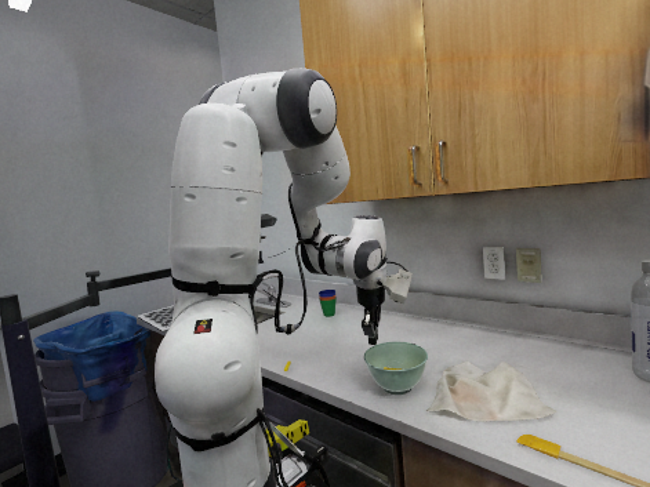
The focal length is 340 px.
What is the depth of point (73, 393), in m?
1.501
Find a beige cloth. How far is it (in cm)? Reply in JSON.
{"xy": [461, 386], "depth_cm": 84.2}
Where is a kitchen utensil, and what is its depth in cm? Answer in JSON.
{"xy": [541, 446], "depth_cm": 64.9}
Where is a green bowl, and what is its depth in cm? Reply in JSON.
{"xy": [385, 355], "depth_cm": 97.4}
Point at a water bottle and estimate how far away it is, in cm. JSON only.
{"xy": [646, 351], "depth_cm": 82.3}
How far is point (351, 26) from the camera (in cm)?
105.2
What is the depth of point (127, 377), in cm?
159.9
